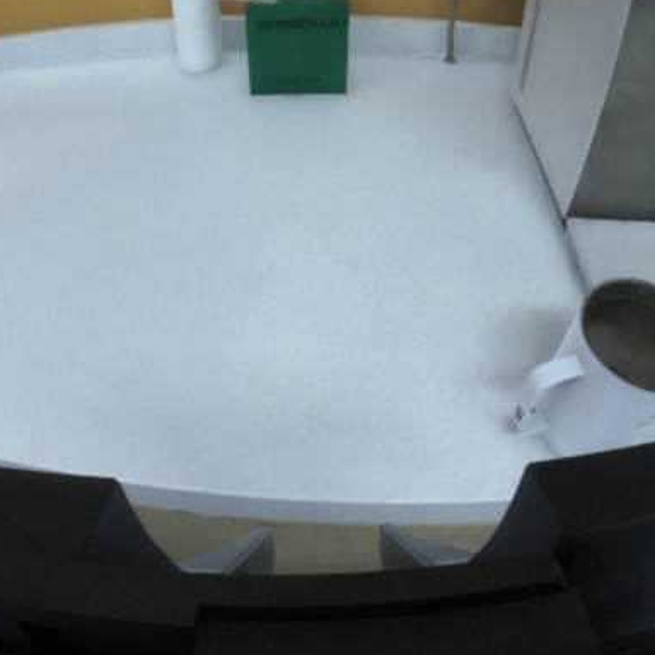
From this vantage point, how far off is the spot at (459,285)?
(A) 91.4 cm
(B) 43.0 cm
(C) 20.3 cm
B

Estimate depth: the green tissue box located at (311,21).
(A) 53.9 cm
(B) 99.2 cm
A

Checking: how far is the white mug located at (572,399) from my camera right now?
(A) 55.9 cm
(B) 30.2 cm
B

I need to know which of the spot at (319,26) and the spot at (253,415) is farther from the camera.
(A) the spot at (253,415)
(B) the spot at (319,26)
B

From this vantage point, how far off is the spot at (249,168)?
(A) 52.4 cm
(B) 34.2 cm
A

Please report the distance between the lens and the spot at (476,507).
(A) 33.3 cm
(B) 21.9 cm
A

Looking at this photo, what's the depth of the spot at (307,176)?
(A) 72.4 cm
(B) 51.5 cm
B

